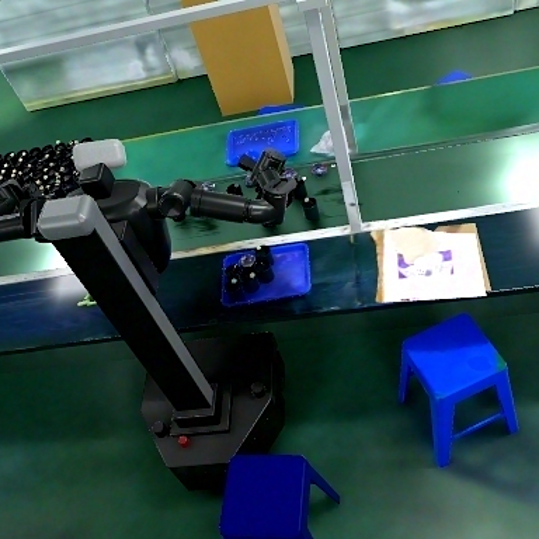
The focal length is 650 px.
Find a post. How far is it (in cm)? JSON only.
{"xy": [330, 110], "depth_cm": 204.2}
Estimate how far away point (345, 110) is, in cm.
257.6
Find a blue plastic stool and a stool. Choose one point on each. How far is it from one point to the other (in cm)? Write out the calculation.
Blue plastic stool: pixel (459, 362), depth ≈ 233.5 cm
Stool: pixel (261, 496), depth ≈ 219.6 cm
Difference across the image ≈ 83.3 cm
Depth difference = 233.5 - 219.6 = 13.9 cm
Total distance = √(difference across the image² + depth difference²) = √(83.3² + 13.9²) = 84.5 cm
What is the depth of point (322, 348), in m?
3.077
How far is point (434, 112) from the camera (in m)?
2.796
